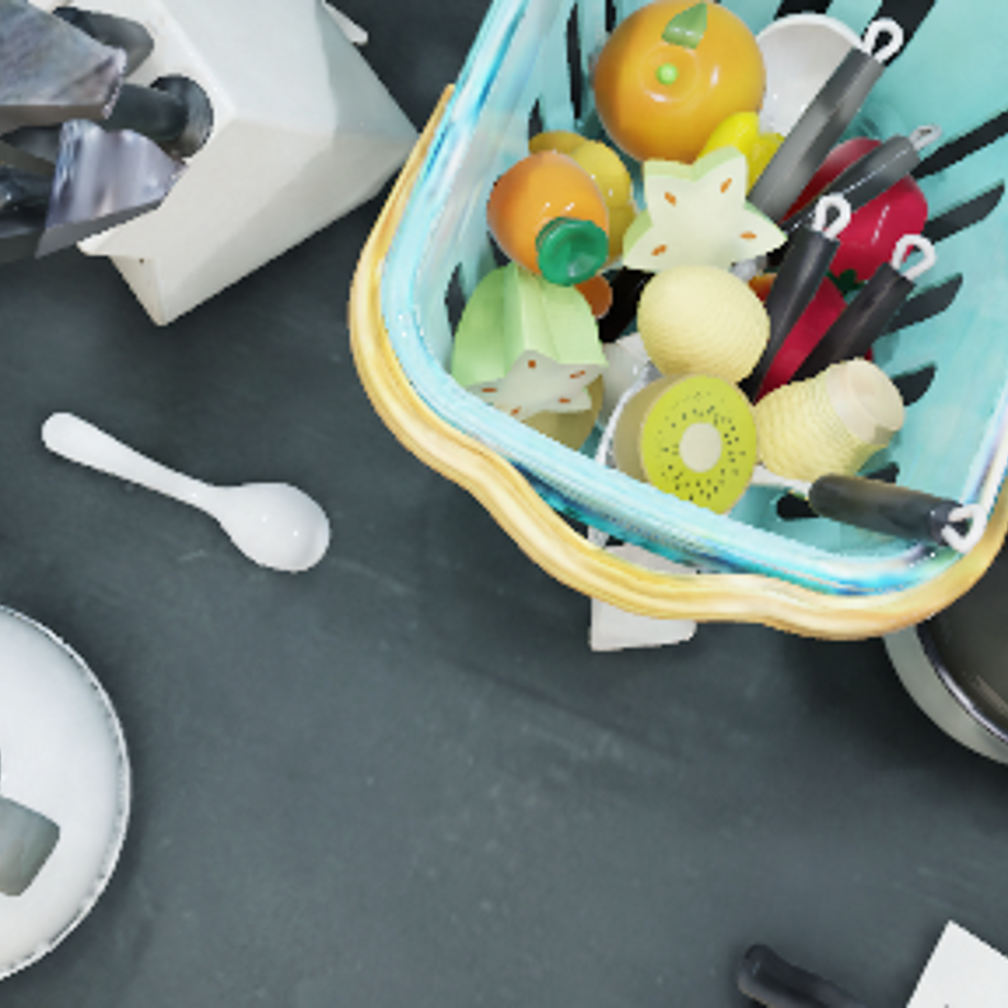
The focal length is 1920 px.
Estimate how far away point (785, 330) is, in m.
0.608
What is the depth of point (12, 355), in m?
0.660
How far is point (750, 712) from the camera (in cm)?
64.2
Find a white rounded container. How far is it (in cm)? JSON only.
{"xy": [54, 775], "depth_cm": 56.9}
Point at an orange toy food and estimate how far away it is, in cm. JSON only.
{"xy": [544, 194], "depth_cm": 58.5}
